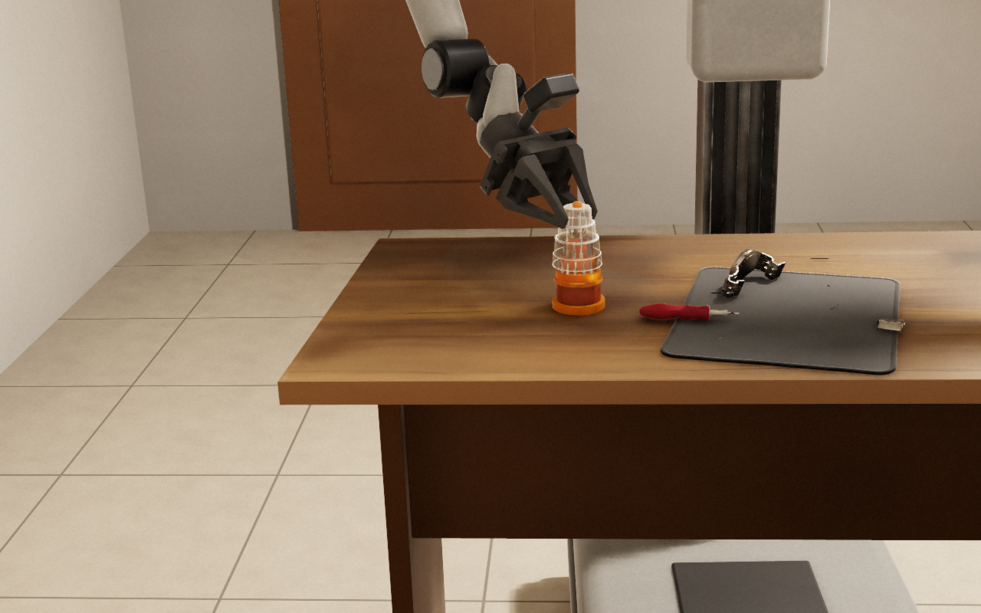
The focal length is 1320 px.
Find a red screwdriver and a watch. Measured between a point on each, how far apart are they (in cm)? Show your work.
Red screwdriver: at (653, 309), depth ≈ 134.1 cm
Watch: at (752, 256), depth ≈ 142.2 cm
Offset across the image ≈ 13.0 cm
Depth offset = 142.2 − 134.1 = 8.1 cm
Total distance = √(offset across the image² + depth offset²) = √(13.0² + 8.1²) = 15.3 cm
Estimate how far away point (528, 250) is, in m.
1.582
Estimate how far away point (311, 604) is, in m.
2.214
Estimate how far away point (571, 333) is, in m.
1.321
